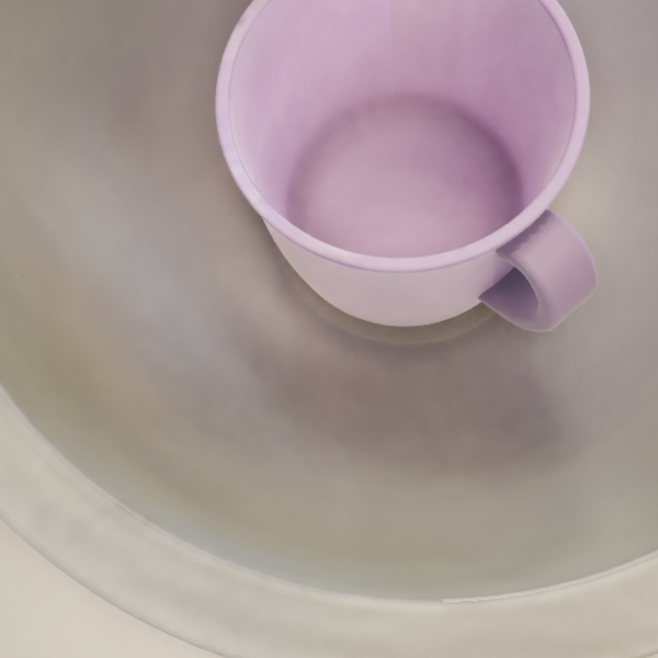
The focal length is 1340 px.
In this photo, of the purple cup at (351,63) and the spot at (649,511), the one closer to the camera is the spot at (649,511).
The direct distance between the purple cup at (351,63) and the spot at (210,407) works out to 6.3 centimeters.
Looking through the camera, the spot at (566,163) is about 18.4 centimeters away.
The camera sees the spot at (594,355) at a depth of 22.7 centimeters.
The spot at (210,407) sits 21.7 centimeters from the camera.
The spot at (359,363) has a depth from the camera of 23.3 centimeters.
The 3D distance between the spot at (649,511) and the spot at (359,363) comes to 6.1 centimeters.
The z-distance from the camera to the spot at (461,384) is 23.1 centimeters.
